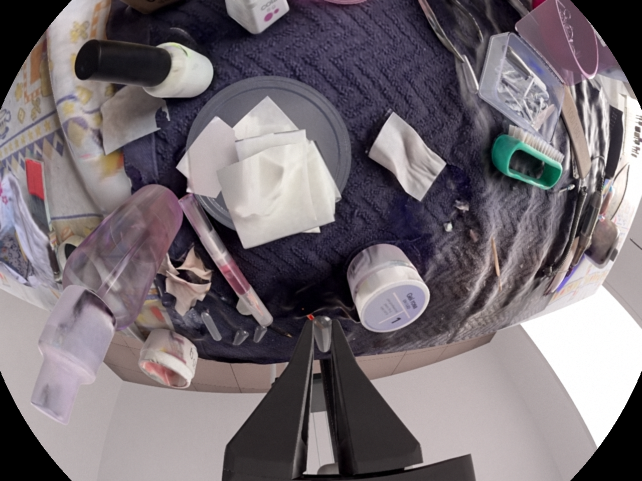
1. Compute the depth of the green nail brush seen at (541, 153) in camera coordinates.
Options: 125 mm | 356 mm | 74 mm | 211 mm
125 mm
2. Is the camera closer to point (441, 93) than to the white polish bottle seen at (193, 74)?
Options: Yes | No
No
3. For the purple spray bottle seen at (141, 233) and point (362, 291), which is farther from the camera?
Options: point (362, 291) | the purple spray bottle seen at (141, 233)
point (362, 291)
